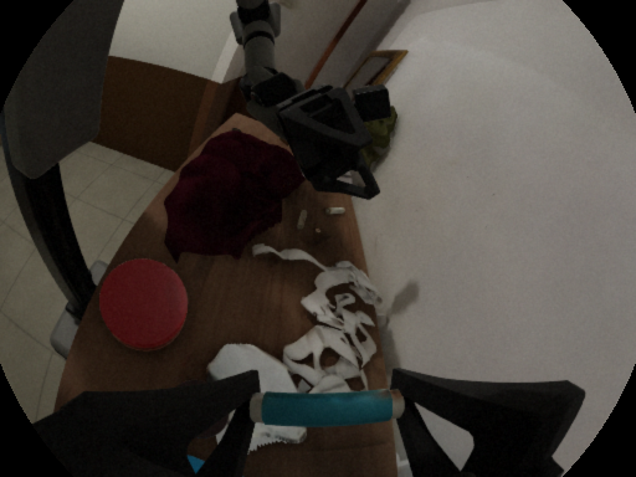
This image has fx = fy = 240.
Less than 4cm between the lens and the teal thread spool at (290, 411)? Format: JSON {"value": false}
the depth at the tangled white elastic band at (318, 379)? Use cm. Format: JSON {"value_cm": 26.3}
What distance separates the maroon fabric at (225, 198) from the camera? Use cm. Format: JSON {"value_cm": 37.7}
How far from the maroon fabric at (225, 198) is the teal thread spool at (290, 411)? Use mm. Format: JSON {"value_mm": 366}
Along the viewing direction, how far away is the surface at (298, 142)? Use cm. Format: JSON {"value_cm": 21.8}
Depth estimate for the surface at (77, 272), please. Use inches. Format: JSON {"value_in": 16.4}
